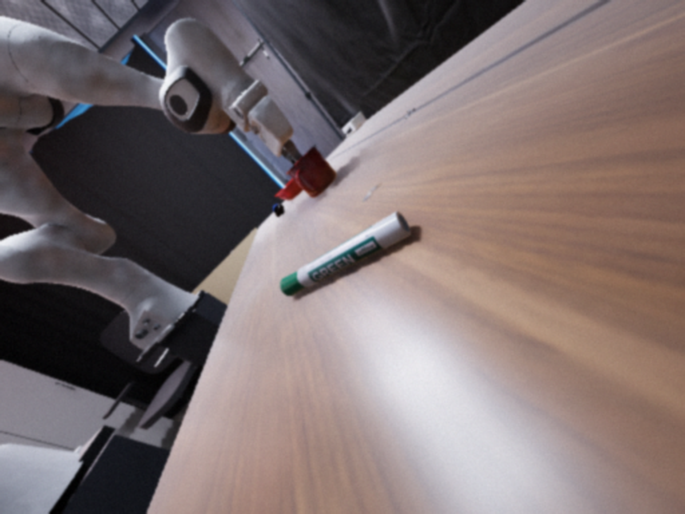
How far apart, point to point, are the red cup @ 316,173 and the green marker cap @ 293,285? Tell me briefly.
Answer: roughly 34.2cm
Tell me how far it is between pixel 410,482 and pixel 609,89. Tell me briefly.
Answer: Estimated: 18.6cm.
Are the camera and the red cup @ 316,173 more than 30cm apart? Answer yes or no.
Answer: Yes.
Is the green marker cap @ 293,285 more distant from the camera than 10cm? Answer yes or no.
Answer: Yes.
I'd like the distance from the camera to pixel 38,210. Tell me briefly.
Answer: About 51.5cm from the camera.
